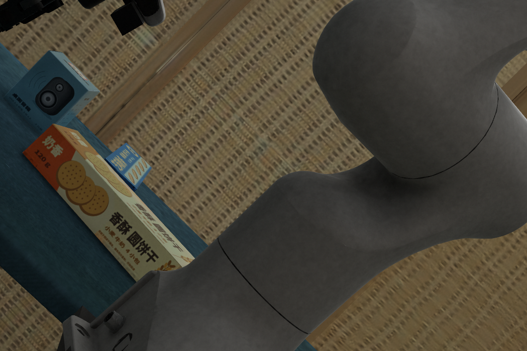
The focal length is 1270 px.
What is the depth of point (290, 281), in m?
0.99
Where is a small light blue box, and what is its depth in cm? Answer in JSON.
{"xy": [55, 90], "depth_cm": 157.7}
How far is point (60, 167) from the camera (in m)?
1.43
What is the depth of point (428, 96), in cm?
93.5
